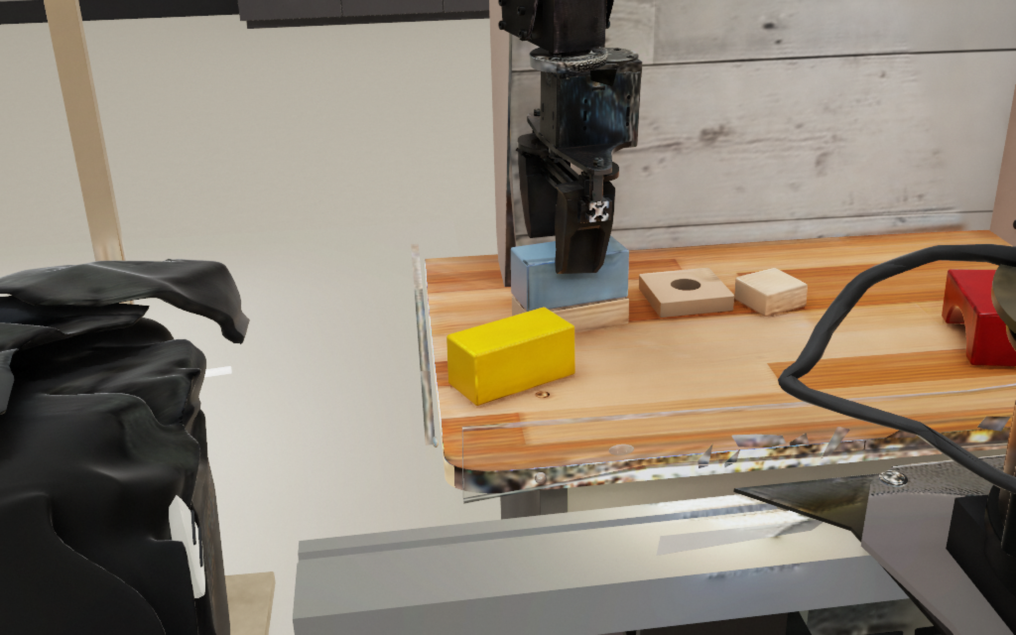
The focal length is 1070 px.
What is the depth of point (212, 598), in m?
0.63
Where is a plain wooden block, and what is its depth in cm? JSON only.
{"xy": [620, 310], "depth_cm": 60.0}
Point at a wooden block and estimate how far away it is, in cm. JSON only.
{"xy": [686, 300], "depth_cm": 61.0}
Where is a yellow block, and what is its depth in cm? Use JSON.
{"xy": [490, 372], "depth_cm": 52.0}
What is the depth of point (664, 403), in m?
0.52
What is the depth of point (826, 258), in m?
0.69
